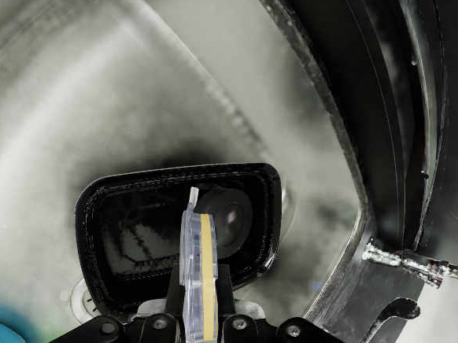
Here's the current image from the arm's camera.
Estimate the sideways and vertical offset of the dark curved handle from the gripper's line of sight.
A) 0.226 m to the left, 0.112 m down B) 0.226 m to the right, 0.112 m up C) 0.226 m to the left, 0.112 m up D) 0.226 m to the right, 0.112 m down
D
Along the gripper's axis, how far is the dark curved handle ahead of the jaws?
0.014 m.
